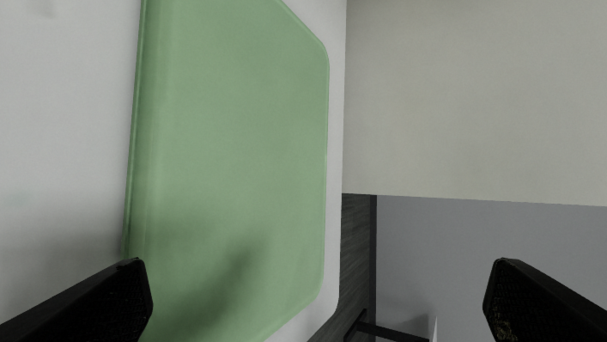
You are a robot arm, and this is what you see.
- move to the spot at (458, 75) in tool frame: right by 20.9 cm; up by 4.7 cm; forward by 38.2 cm
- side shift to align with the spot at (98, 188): left by 13.1 cm
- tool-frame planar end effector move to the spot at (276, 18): left by 5.2 cm; up by 10.8 cm
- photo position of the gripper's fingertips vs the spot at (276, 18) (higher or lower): lower
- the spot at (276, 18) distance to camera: 28.5 cm
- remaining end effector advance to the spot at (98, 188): 7.9 cm
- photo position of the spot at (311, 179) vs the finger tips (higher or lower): higher
